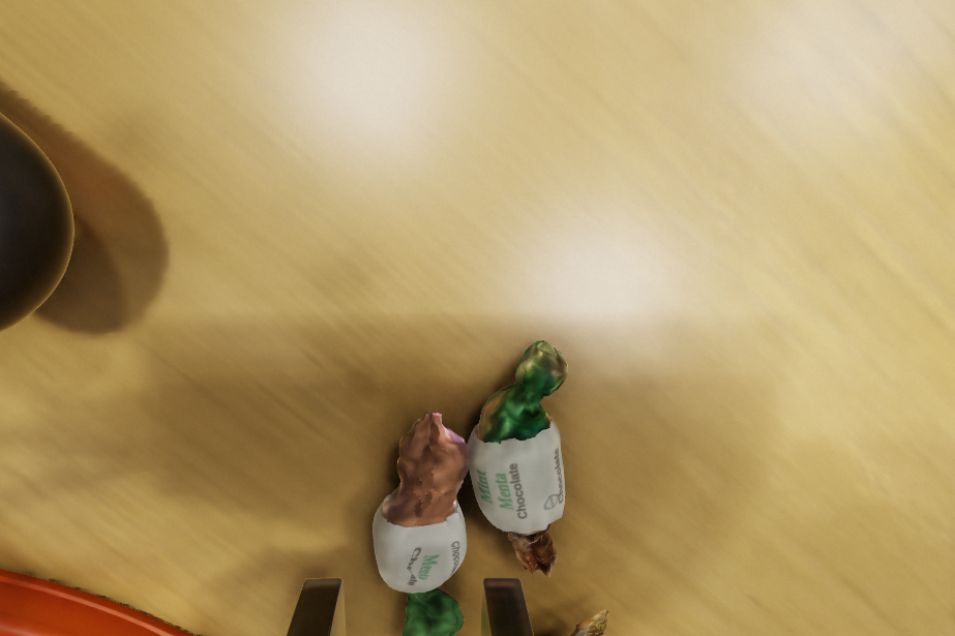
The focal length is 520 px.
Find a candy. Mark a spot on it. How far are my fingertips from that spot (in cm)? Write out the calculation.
Where the fingertips would meet: pixel (413, 615), depth ≈ 10.1 cm
Candy: pixel (424, 500), depth ≈ 11.1 cm
Forward = object depth − fingertip depth = 11.1 − 10.1 = 1.0 cm
Right of the fingertips ≈ 0.2 cm
Down from the fingertips ≈ -1.9 cm
Distance = √(forward² + right² + down²) = √(1.0² + 0.2² + (-1.9)²) = 2.2 cm
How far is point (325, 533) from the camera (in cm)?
13.0
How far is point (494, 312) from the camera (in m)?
0.116
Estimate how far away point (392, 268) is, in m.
0.114
